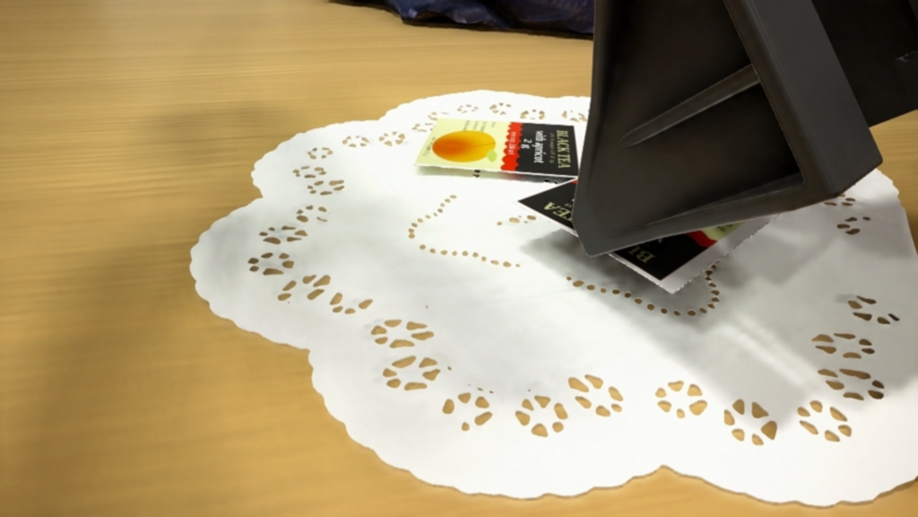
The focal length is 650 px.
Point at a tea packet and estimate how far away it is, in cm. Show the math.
Pixel: (514, 154)
Endpoints: (426, 139), (580, 150)
Size in pixels = sqrt((580 - 426)**2 + (150 - 139)**2) = 154 px
True size ~ 6.3 cm
Distance from the camera = focal length * true size / size in pixels = 650 * 6.3 / 154 = 26.6 cm
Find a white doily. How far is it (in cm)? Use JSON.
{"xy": [773, 309], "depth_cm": 18.6}
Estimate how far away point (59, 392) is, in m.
0.151
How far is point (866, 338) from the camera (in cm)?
17.4
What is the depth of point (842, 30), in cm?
17.4
